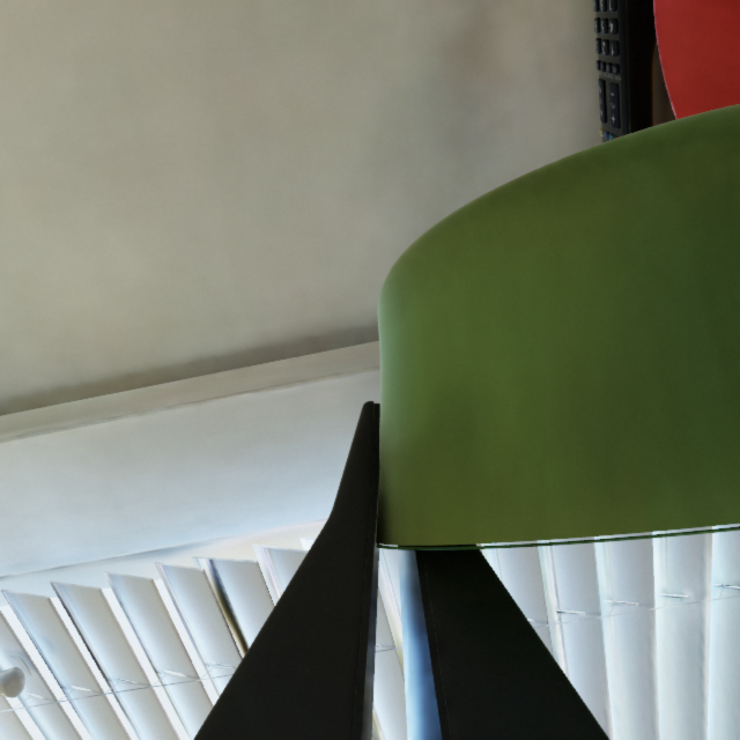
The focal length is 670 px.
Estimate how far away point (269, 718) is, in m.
0.076
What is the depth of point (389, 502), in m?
0.099
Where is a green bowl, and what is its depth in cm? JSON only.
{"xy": [518, 421], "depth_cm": 7.8}
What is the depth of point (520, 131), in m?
0.470
